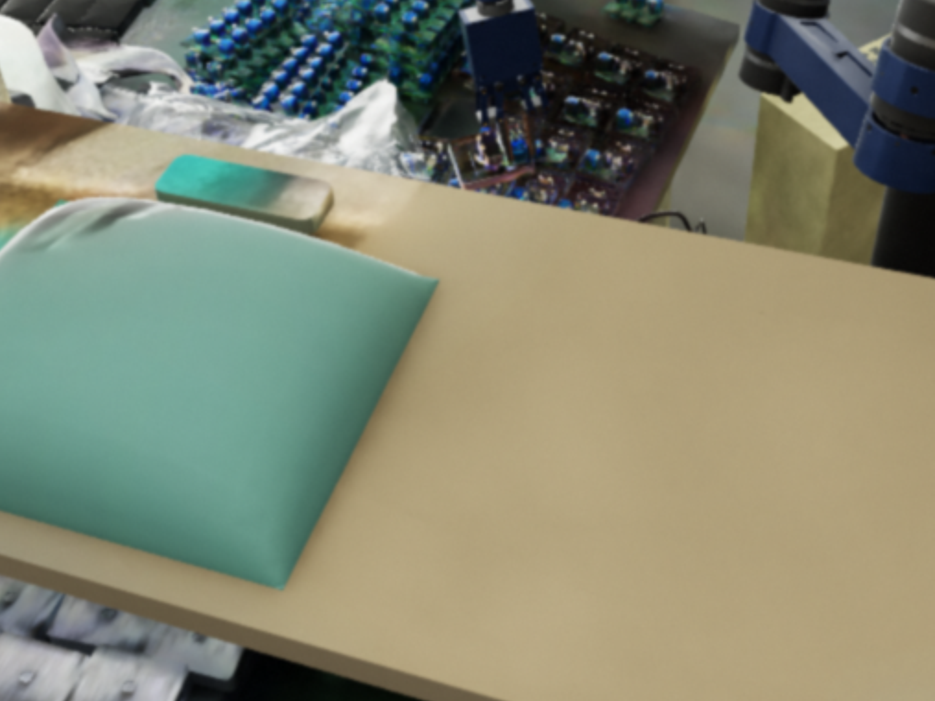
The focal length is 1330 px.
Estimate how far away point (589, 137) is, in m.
1.817
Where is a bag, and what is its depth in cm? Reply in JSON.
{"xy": [190, 447], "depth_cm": 87.3}
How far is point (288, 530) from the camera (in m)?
0.882
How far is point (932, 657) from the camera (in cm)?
82.4
